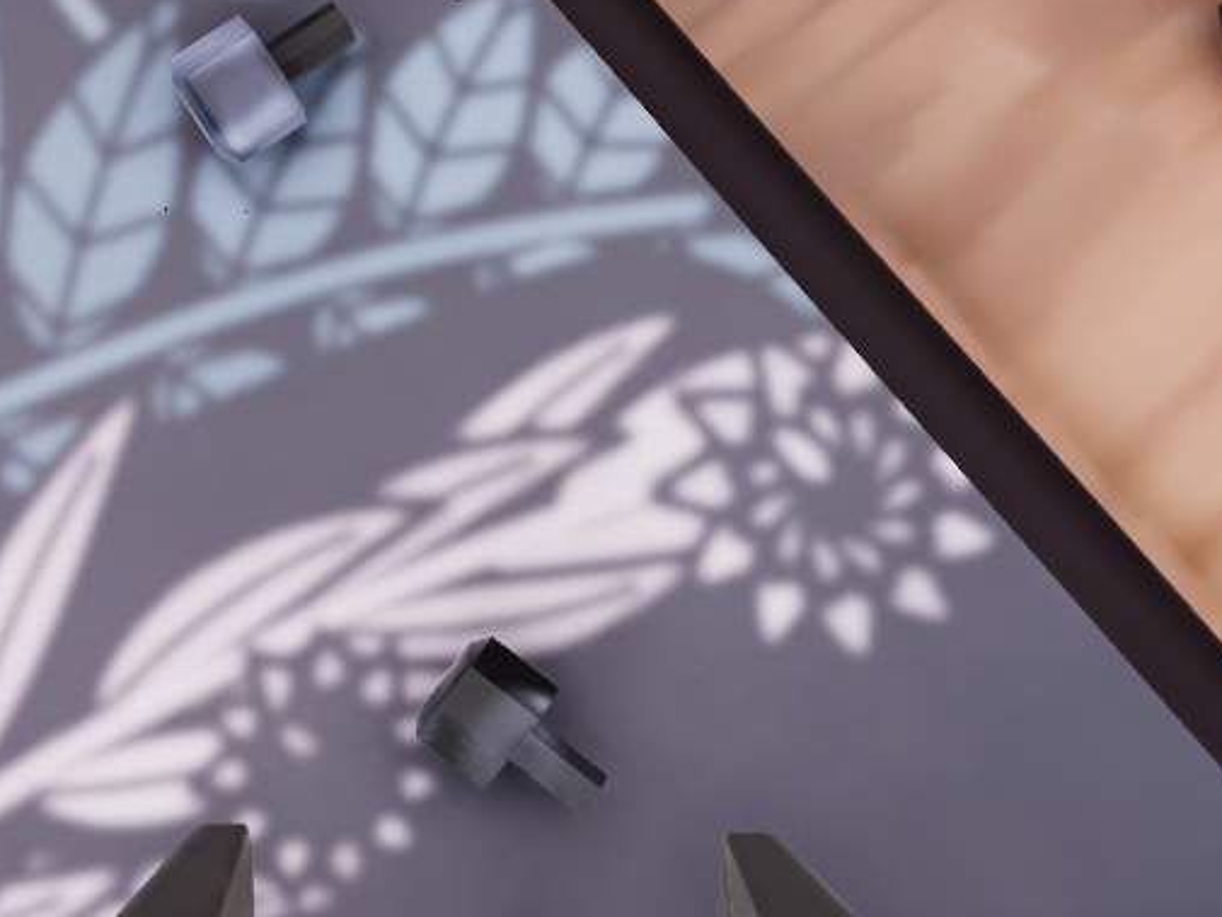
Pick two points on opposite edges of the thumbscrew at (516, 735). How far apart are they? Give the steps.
True span: about 1.5 cm
Edges: (442, 676), (594, 798)
Apparent span = sqrt((594 - 442)^2 + (798 - 676)^2) = 195 px
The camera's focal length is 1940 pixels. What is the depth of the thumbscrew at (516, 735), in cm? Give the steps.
Distance from the camera = focal length * true span / apparent span = 1940 * 1.5 / 195 = 14.9 cm
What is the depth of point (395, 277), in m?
0.16
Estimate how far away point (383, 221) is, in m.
0.16
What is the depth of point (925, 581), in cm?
15.6
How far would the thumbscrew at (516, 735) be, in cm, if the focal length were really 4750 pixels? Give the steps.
Distance from the camera = focal length * true span / apparent span = 4750 * 1.5 / 195 = 36.5 cm
